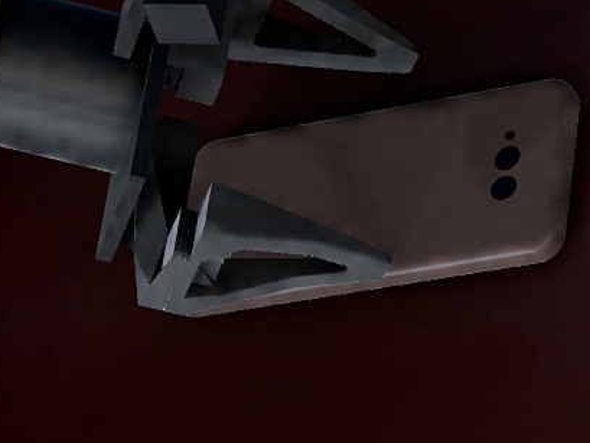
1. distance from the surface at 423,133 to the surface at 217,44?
My estimate is 0.5 feet.
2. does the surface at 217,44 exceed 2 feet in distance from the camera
Yes.
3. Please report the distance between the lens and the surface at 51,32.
4.2 feet from the camera.
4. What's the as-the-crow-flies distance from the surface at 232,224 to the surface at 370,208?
Roughly 0.3 feet in a straight line.
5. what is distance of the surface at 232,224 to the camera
It's roughly 4.1 feet from the lens.
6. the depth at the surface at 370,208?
Close to 4.4 feet.
